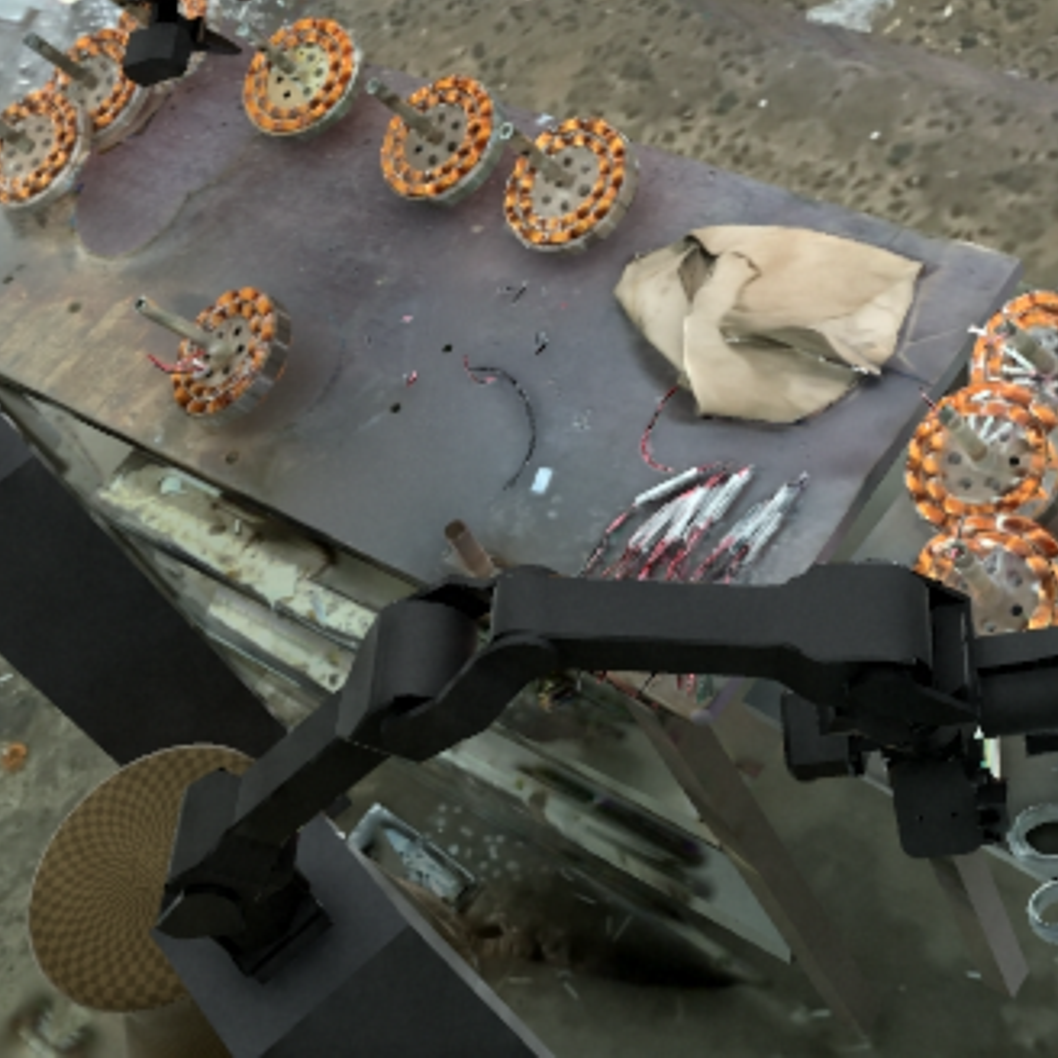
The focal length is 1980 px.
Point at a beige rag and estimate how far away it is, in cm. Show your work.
Position in the image: (798, 349)
Endpoints: (629, 314), (896, 333)
Span in pixels = √((896 − 629)² + (333 − 314)²) = 268 px
Physical span ≈ 21.8 cm
Depth = focal length × physical span ÷ span in pixels = 1980 × 21.8 ÷ 268 = 161.1 cm
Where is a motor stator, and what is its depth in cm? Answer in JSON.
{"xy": [304, 56], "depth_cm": 186.8}
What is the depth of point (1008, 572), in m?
1.36
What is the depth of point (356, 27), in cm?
349.5
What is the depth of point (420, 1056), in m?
1.42
